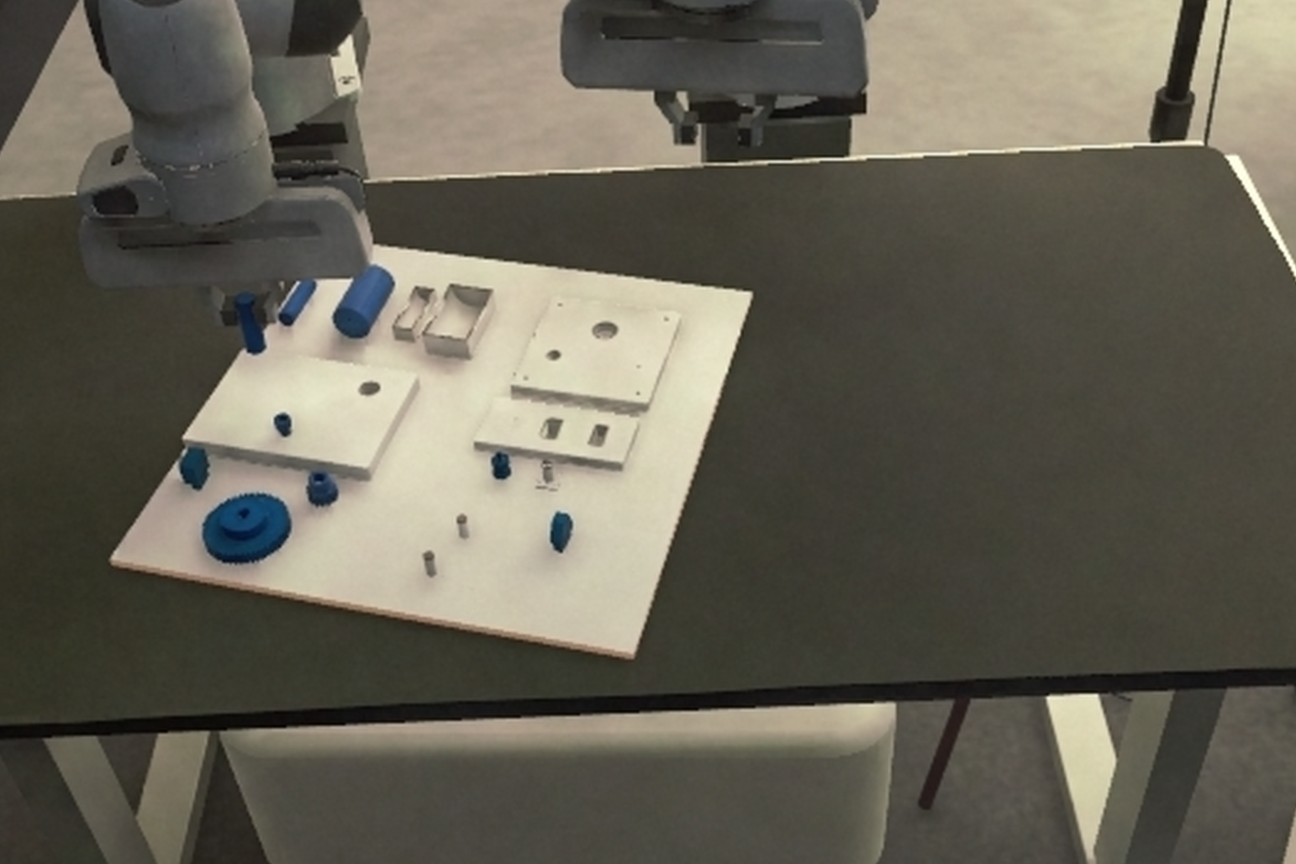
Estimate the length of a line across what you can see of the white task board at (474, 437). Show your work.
True span ≈ 38.0 cm
Opposite edges: (214, 391), (693, 476)
Apparent span = √((693 - 214)² + (476 - 391)²) = 486 px
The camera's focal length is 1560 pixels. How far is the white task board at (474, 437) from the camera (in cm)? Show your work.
Depth = focal length · true span / apparent span = 1560 · 38.0 / 486 = 122.0 cm
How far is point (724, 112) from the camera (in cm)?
149.5
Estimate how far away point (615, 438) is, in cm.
116.0
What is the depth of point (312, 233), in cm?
110.1
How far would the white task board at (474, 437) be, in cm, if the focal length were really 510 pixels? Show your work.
Depth = focal length · true span / apparent span = 510 · 38.0 / 486 = 39.9 cm
